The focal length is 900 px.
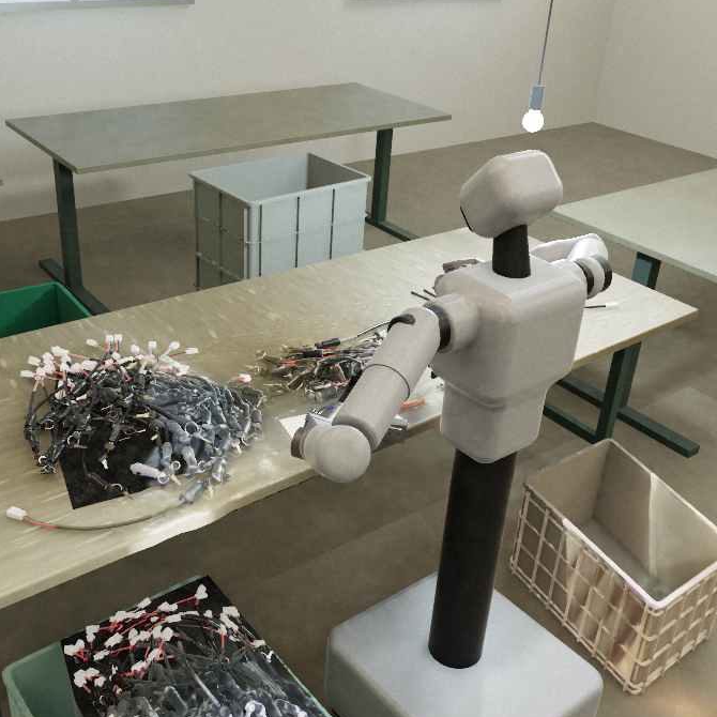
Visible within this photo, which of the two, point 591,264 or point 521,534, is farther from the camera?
point 521,534

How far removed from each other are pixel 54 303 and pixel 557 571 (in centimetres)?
186.6

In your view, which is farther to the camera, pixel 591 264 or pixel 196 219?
pixel 196 219

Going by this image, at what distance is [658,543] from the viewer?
2.78 m

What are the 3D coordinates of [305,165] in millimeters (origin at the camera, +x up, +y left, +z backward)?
(770, 211, -3591)

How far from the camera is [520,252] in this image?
5.489 ft

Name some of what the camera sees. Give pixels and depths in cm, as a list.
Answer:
- plastic bin (595, 531): 300.8 cm

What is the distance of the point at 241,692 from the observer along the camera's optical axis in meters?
1.77

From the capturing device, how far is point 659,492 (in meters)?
2.74

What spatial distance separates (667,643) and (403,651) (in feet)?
2.52

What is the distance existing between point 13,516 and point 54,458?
0.590 ft

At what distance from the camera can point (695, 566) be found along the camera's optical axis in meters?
2.65

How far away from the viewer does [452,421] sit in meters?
1.82

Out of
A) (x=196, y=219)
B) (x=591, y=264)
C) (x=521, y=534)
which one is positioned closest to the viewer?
(x=591, y=264)

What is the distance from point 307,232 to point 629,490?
1.40 metres

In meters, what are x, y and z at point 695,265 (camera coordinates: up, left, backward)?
(0.319, -1.158, -3.133)

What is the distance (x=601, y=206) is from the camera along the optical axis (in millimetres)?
3643

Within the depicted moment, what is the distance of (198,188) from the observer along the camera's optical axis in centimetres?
324.7
